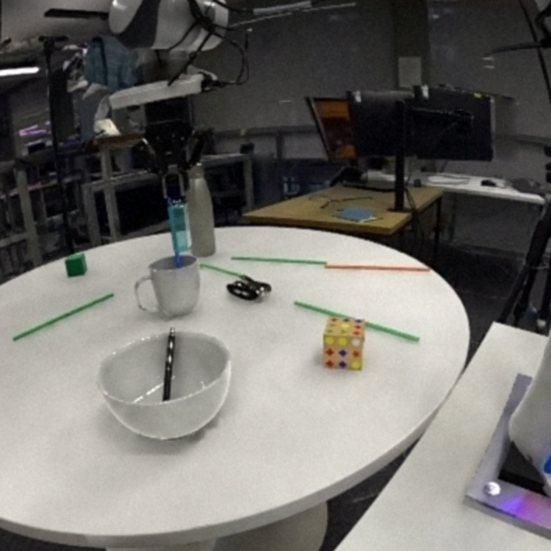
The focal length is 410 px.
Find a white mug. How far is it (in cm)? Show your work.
Pixel: (178, 298)
Edge pixels: (134, 285), (201, 285)
Size in the image = 201 - 134 = 67 px
Real size ≈ 12.1 cm
Depth = focal length * real size / size in the image = 410 * 12.1 / 67 = 74.0 cm
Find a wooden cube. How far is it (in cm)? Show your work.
Pixel: (344, 353)
Edge pixels: (344, 317), (344, 368)
Size in the image = 368 - 317 = 51 px
Real size ≈ 7.3 cm
Depth = focal length * real size / size in the image = 410 * 7.3 / 51 = 58.7 cm
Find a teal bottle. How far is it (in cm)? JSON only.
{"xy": [178, 224], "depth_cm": 65.5}
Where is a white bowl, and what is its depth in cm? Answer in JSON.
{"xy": [136, 390], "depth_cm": 48.7}
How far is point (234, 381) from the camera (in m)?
0.55
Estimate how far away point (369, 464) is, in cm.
40.4
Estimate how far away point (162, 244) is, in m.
1.24
